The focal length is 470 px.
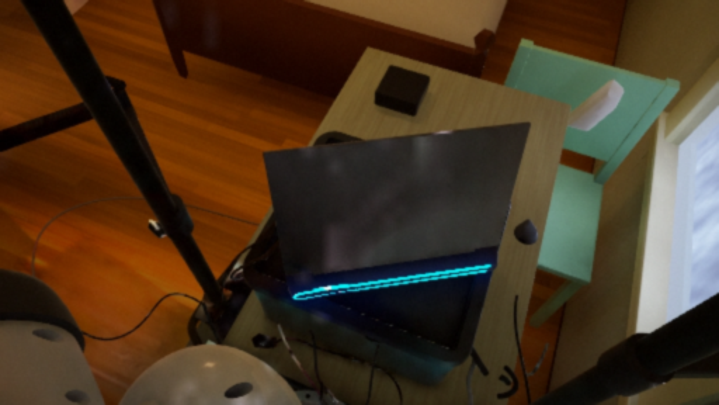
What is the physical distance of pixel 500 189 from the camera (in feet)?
2.270

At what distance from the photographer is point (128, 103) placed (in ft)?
2.576

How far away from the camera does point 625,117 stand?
4.598 ft

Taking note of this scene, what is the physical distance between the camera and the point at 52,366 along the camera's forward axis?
19.8cm

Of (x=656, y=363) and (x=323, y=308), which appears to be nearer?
(x=656, y=363)

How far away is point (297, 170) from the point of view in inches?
23.83

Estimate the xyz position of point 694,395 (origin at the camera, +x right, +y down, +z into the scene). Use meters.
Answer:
(0.626, 0.361, 0.884)

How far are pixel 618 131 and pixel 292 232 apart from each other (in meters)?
1.205

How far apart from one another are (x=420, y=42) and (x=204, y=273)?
129.2cm

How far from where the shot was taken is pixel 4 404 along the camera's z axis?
0.173 meters

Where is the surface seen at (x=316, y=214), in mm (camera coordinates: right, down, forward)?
(-60, 17, 662)

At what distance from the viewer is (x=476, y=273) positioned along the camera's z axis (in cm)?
79.4

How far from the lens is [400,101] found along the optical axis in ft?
4.016

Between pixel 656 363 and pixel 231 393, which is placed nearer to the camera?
pixel 231 393

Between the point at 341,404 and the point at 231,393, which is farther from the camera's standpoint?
the point at 341,404

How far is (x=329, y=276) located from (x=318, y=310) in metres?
0.058

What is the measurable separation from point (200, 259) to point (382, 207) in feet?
1.044
